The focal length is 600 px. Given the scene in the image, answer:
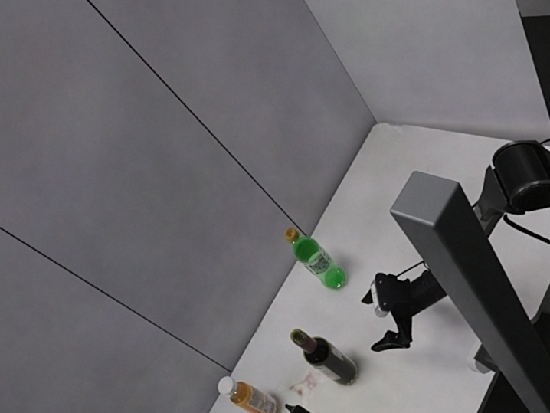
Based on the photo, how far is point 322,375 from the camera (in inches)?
54.39

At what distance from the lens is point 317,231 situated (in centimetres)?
160.9

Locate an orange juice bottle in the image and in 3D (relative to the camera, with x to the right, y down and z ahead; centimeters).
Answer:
[245, 391], at (-6.4, 39.8, 129.2)

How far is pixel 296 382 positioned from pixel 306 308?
0.19 m

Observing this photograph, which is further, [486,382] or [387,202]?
[387,202]

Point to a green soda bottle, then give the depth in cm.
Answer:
(305,252), 134.5 cm

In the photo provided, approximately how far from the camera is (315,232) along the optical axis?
1.61 meters

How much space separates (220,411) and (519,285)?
2.473ft

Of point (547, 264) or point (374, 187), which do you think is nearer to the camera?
point (547, 264)

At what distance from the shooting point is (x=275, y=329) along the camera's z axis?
4.963ft

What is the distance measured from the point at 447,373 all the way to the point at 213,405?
584mm

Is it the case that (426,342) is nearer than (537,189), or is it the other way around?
(537,189)

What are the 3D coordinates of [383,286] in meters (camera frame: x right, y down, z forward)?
(0.201, 0.148, 1.118)

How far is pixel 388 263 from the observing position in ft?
4.75

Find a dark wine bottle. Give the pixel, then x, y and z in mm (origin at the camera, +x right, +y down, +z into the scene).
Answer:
(347, 369), at (156, 351, 1297)

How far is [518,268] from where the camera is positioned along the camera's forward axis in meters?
1.28

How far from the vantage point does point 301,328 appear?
4.840 feet

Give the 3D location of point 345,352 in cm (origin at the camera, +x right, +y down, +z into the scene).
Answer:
(16.1, 33.6, 138.1)

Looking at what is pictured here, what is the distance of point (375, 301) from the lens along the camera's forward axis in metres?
1.11

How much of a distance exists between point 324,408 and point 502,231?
0.56m
